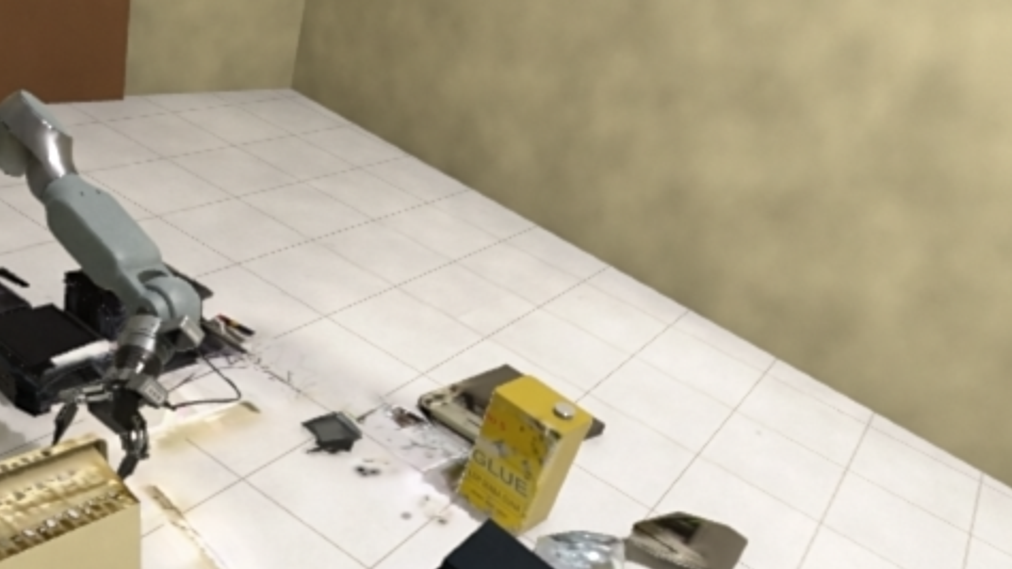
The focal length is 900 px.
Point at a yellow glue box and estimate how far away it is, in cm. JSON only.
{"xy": [520, 427], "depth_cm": 160.8}
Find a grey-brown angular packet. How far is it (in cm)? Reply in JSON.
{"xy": [687, 550], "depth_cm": 169.9}
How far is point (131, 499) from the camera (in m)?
1.114
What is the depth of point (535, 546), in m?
1.678
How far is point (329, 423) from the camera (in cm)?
184.0
